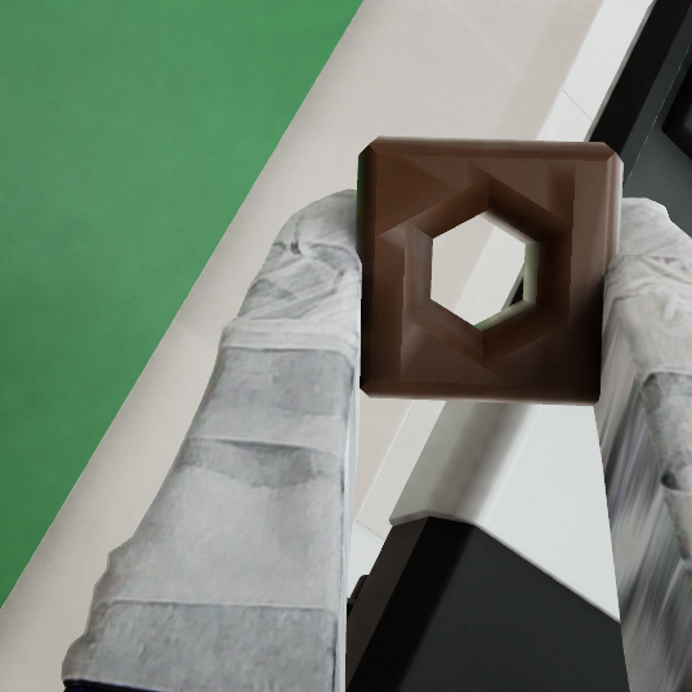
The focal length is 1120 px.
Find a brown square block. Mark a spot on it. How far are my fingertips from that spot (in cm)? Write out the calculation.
Where the fingertips would meet: pixel (474, 224), depth ~ 12.3 cm
Brown square block: pixel (572, 184), depth ~ 10.8 cm
Ahead = object depth - fingertip depth = 10.8 - 12.3 = -1.5 cm
Right of the fingertips ~ 0.8 cm
Down from the fingertips ~ -0.3 cm
Distance = sqrt(ahead**2 + right**2 + down**2) = sqrt((-1.5)**2 + 0.8**2 + (-0.3)**2) = 1.7 cm
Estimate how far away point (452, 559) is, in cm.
37.8
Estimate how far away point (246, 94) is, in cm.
24.7
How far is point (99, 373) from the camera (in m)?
0.229
